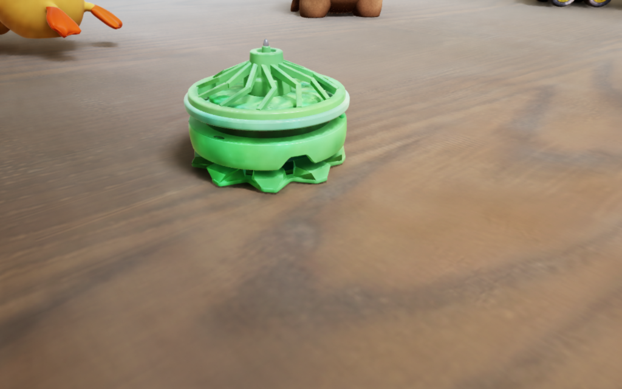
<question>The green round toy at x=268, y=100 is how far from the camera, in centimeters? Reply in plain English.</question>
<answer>The camera is 13 cm from the green round toy at x=268, y=100.</answer>
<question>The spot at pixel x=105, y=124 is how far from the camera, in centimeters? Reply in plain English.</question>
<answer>The camera is 18 cm from the spot at pixel x=105, y=124.</answer>
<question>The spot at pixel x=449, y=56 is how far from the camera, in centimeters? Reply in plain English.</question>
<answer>The camera is 29 cm from the spot at pixel x=449, y=56.</answer>
